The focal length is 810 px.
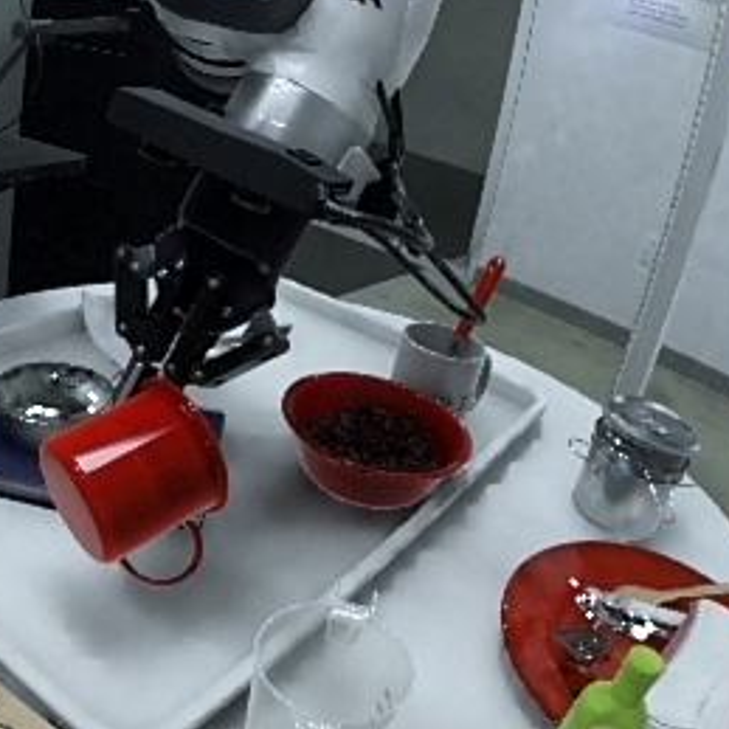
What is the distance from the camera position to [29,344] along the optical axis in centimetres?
76.4

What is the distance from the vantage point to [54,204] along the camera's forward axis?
7.007 ft

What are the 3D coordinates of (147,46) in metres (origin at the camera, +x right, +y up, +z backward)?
(-0.487, 0.767, -1.790)

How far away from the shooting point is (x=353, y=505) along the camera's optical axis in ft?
2.15

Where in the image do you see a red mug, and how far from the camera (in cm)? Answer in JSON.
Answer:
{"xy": [119, 448], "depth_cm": 41.8}

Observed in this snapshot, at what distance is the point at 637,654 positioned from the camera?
1.274ft

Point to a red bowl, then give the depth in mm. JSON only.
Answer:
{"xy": [313, 392], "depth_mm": 707}

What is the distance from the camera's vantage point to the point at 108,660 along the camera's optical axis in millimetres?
441

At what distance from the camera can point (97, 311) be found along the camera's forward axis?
2.712ft

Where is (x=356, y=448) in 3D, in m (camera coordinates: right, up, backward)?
(-0.007, -0.072, -0.695)

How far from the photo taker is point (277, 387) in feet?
2.65

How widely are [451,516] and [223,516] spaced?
199 mm

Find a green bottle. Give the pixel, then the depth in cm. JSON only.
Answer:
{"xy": [612, 716], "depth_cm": 38.9}

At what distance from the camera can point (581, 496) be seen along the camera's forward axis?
0.73m

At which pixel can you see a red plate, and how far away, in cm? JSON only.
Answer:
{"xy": [533, 595], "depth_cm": 57.9}

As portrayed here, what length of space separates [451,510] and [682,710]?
274mm
